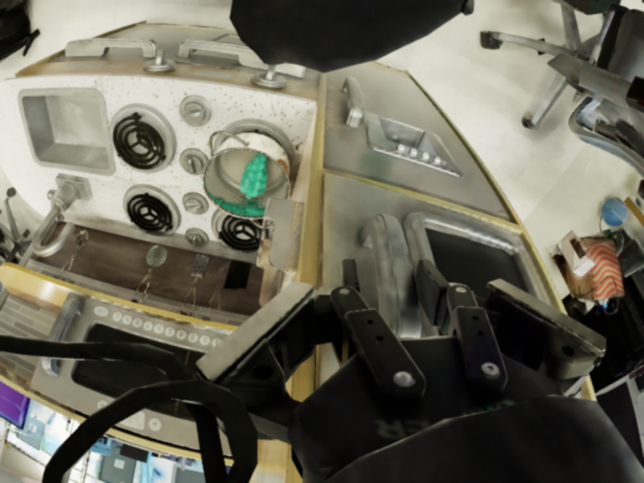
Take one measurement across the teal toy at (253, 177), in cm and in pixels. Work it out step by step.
True size ≈ 5.9 cm
Edge pixels: (253, 158), (253, 197)
Apparent size = 197 - 158 = 39 px
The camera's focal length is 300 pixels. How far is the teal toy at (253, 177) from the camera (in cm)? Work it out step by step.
Distance = focal length * true size / apparent size = 300 * 5.9 / 39 = 45.4 cm
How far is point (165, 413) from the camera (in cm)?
28.9
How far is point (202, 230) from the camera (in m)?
0.59
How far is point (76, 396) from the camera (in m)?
0.25
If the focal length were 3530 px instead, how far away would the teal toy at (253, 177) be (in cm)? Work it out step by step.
Distance = focal length * true size / apparent size = 3530 * 5.9 / 39 = 534.0 cm
